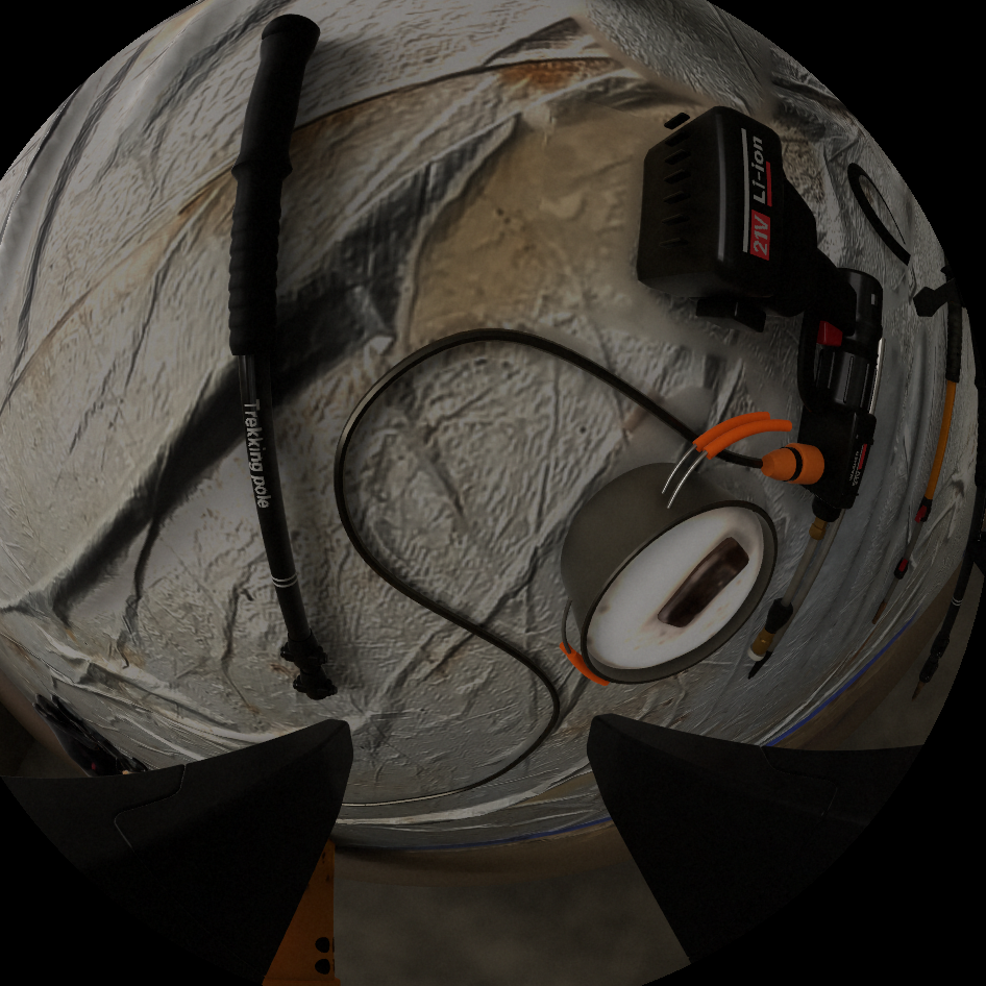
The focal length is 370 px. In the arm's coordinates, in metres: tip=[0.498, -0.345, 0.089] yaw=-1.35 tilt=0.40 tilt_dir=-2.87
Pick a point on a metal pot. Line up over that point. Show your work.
Metal pot: pixel (665, 515)
Where the gripper would land: (454, 464)
Gap right in the image ≈ 0.093 m
Gap up in the image ≈ -0.002 m
Image right, in the arm's axes = (cos(yaw), sin(yaw)) = (cos(-1.35), sin(-1.35)) = (0.219, -0.976)
Image up, in the arm's axes = (-sin(yaw), cos(yaw)) = (0.976, 0.219)
Move = gap right · image right + gap up · image up = 0.093 · (0.219, -0.976) + (-0.002) · (0.976, 0.219) = (0.018, -0.091) m
Target = tip + move = (0.498, -0.345) + (0.018, -0.091) = (0.516, -0.436) m
Distance to move = √(0.018² + (-0.091)²) = 0.093 m
Already lined up (within 0.02 m)? 0.093 ≥ 0.02, so no
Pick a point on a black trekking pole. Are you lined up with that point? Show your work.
Black trekking pole: pixel (265, 175)
Where the gripper would land: (454, 464)
Gap right in the image ≈ -0.085 m
Gap up in the image ≈ 0.151 m
Image right, in the arm's axes = (cos(yaw), sin(yaw)) = (cos(-1.35), sin(-1.35)) = (0.219, -0.976)
Image up, in the arm's axes = (-sin(yaw), cos(yaw)) = (0.976, 0.219)
Move = gap right · image right + gap up · image up = -0.085 · (0.219, -0.976) + 0.151 · (0.976, 0.219) = (0.129, 0.116) m
Target = tip + move = (0.498, -0.345) + (0.129, 0.116) = (0.627, -0.229) m
Distance to move = √(0.129² + 0.116²) = 0.173 m
Lined up (within 0.02 m)? 0.173 ≥ 0.02, so no
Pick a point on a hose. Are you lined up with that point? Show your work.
Hose: pixel (655, 409)
Where the gripper would land: (454, 464)
Gap right in the image ≈ 0.105 m
Gap up in the image ≈ 0.036 m
Image right, in the arm's axes = (cos(yaw), sin(yaw)) = (cos(-1.35), sin(-1.35)) = (0.219, -0.976)
Image up, in the arm's axes = (-sin(yaw), cos(yaw)) = (0.976, 0.219)
Move = gap right · image right + gap up · image up = 0.105 · (0.219, -0.976) + 0.036 · (0.976, 0.219) = (0.058, -0.095) m
Target = tip + move = (0.498, -0.345) + (0.058, -0.095) = (0.556, -0.440) m
Distance to move = √(0.058² + (-0.095)²) = 0.111 m
Lined up (within 0.02 m)? 0.111 ≥ 0.02, so no
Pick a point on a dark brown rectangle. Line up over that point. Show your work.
Dark brown rectangle: pixel (696, 586)
Where the gripper would land: (454, 464)
Gap right in the image ≈ 0.124 m
Gap up in the image ≈ -0.042 m
Image right, in the arm's axes = (cos(yaw), sin(yaw)) = (cos(-1.35), sin(-1.35)) = (0.219, -0.976)
Image up, in the arm's axes = (-sin(yaw), cos(yaw)) = (0.976, 0.219)
Move = gap right · image right + gap up · image up = 0.124 · (0.219, -0.976) + (-0.042) · (0.976, 0.219) = (-0.014, -0.130) m
Target = tip + move = (0.498, -0.345) + (-0.014, -0.130) = (0.484, -0.475) m
Distance to move = √((-0.014)² + (-0.130)²) = 0.131 m
Already lined up (within 0.02 m)? 0.131 ≥ 0.02, so no
